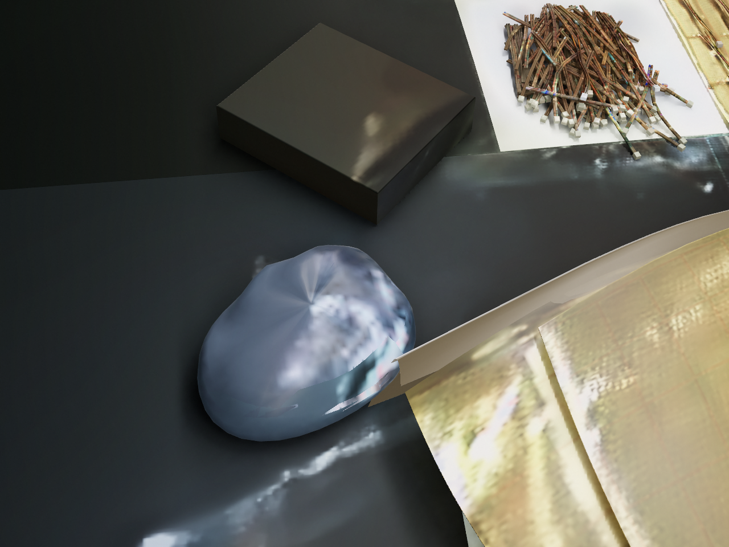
A straight line from the small dark box at (382, 126) to the blue-grey rounded blob at (318, 304) would be 0.159 m long.
Of the small dark box at (382, 126) and the blue-grey rounded blob at (318, 304), the more distant from the viewpoint is the small dark box.
The camera is separated from point (103, 266) by 0.643 m.
